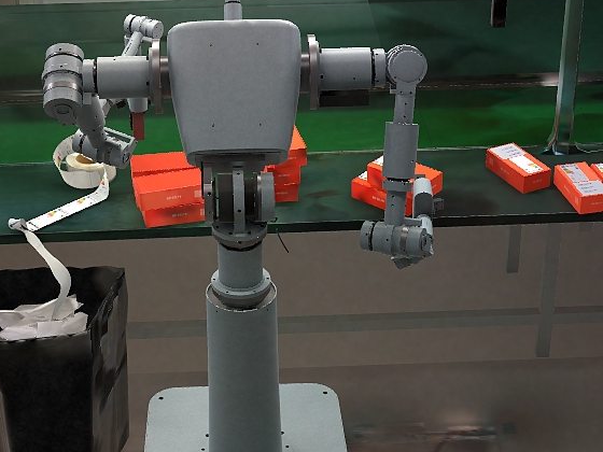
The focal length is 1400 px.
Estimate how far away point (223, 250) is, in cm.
311.3
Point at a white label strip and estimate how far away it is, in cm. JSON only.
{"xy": [56, 264], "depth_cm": 373.9}
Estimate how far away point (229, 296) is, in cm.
314.0
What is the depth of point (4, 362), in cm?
357.3
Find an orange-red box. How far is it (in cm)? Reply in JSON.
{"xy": [503, 160], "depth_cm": 392.5}
